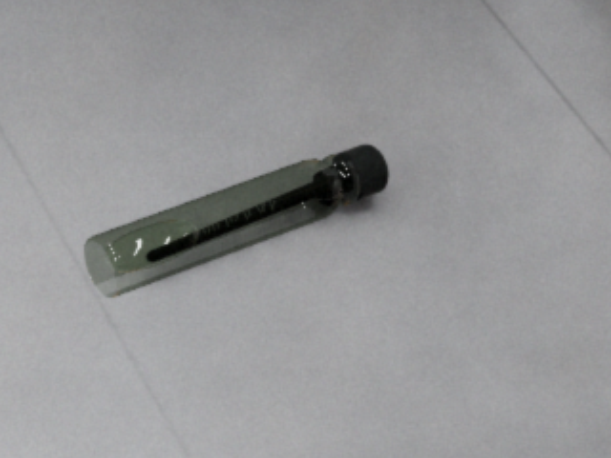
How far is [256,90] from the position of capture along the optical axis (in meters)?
0.41

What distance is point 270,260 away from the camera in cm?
38.0

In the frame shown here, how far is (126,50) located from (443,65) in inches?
2.08

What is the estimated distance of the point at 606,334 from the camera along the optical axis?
377 millimetres

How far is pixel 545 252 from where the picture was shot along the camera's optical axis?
38.9cm

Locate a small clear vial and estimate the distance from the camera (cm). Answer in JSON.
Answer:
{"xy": [231, 226], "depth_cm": 37.3}

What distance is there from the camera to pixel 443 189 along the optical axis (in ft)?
1.30

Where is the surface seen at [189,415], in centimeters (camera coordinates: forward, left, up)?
(35.3, 1.6, -2.6)

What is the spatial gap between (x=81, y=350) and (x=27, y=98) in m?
0.06

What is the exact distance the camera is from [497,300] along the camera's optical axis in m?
0.38

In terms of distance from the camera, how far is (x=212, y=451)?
13.70 inches

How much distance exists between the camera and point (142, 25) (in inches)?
16.53

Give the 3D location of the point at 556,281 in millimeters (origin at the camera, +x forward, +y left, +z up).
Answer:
(385, -38, -8)
